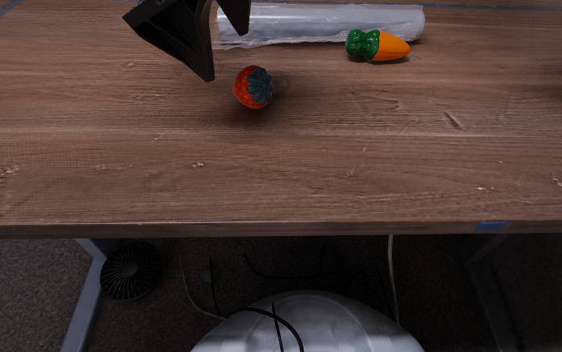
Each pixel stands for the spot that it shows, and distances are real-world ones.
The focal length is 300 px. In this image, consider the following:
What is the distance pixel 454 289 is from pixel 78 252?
1.46 m

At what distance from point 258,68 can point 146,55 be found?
0.19 metres

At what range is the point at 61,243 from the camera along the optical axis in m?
1.23

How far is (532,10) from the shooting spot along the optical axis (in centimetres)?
57.2

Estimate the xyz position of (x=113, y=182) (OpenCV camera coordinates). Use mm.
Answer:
(-152, 5, 281)

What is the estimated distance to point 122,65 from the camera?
404mm

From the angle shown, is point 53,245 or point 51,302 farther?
point 53,245

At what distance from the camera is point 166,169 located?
293 mm

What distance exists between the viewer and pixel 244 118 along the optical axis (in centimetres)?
34.3

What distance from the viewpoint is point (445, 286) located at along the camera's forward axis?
1.16 metres

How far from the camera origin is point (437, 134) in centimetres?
33.6

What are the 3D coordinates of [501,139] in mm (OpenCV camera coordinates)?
(247, -41, 333)

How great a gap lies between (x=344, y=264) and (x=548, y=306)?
628 mm

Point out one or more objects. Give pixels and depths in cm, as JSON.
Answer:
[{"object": "red toy fruit", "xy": [260, 89], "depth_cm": 32.9}, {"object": "floor fan", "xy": [125, 285], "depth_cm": 108.1}, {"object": "orange toy carrot", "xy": [380, 49], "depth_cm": 40.5}]

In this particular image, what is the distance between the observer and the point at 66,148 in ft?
1.01

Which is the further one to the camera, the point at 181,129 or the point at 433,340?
the point at 433,340

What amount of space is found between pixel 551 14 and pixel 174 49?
71.2 cm

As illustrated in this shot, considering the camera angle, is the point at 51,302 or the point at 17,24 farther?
the point at 51,302
